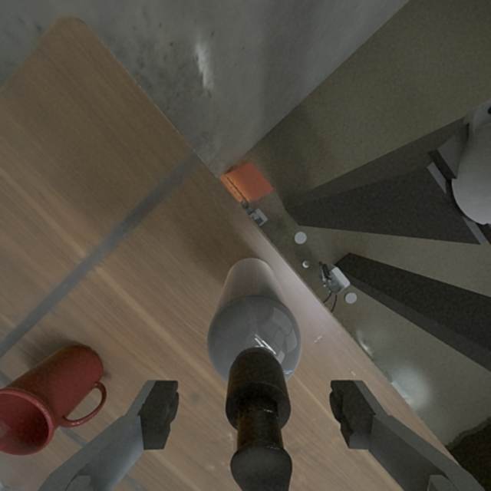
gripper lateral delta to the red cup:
23.8 cm to the left
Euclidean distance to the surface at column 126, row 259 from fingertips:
24.6 cm
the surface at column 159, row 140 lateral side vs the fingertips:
left
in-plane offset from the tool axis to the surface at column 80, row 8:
21.4 cm to the left; 35.1 cm up
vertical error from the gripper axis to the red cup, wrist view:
13.2 cm down
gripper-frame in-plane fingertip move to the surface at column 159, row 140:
11.9 cm to the left; 19.1 cm up
